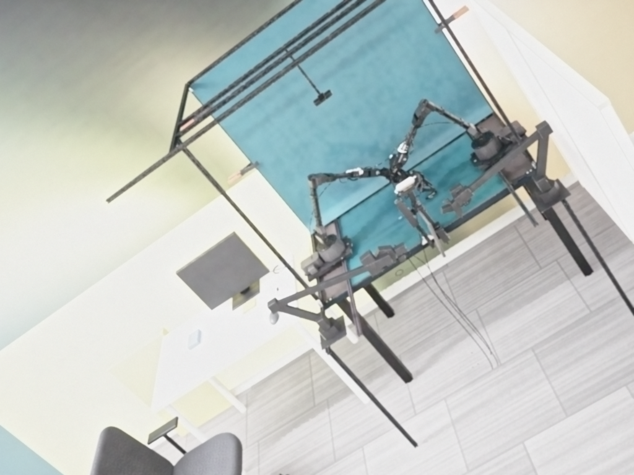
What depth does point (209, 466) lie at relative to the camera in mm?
3907

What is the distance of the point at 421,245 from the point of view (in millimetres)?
3710

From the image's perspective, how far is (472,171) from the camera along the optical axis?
3.902 meters

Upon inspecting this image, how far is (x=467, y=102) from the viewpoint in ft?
13.694

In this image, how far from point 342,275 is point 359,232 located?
0.754 metres

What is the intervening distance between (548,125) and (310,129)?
1420 millimetres

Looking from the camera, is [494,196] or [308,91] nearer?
[494,196]

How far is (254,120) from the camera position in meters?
4.134

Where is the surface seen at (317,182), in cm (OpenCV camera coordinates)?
(0.5, -27.3, 389.4)

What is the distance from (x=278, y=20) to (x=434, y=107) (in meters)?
0.895

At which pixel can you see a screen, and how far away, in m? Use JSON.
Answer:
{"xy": [237, 276], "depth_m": 4.399}

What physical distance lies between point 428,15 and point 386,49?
0.268 metres

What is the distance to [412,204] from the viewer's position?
360.5 cm

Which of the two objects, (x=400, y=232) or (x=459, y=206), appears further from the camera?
(x=400, y=232)

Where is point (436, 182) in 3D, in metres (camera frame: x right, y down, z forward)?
(0.613, -0.283, 4.039)

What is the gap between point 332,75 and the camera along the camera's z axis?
405.0 centimetres

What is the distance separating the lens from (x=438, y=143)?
13.940 feet

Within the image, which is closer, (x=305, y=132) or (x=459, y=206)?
(x=459, y=206)
